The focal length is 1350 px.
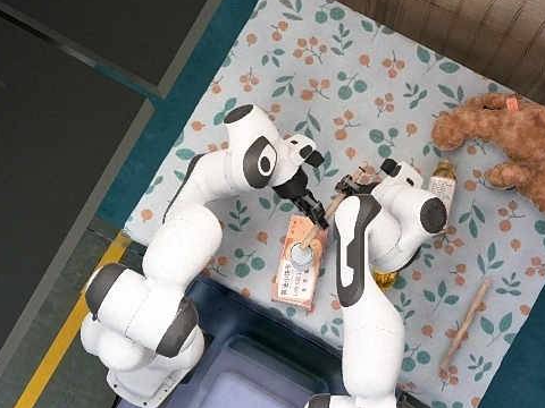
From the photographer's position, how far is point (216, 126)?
3.179m

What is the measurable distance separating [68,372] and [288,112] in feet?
3.807

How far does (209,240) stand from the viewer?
8.126ft

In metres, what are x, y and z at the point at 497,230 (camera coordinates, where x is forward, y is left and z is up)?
(3.123, -0.521, -0.062)

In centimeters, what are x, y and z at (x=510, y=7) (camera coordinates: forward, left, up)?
(317.3, -55.8, 46.2)

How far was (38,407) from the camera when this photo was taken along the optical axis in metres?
3.851

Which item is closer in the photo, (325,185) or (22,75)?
(22,75)

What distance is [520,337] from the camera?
3.090 meters

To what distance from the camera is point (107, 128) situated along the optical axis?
107.4 cm

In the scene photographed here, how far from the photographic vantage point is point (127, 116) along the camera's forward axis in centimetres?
107.5

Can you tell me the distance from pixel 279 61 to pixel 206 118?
22.1 cm

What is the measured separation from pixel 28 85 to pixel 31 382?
288.8cm

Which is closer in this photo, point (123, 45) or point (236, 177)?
point (123, 45)

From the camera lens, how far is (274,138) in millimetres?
2725

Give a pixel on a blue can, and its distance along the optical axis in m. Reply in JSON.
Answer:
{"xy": [301, 256], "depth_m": 2.938}

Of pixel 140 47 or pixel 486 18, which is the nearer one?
pixel 140 47

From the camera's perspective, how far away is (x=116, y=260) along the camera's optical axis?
389.7cm

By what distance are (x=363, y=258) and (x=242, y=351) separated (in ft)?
2.945

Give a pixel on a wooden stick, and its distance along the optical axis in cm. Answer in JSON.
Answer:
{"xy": [467, 320], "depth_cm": 308.3}
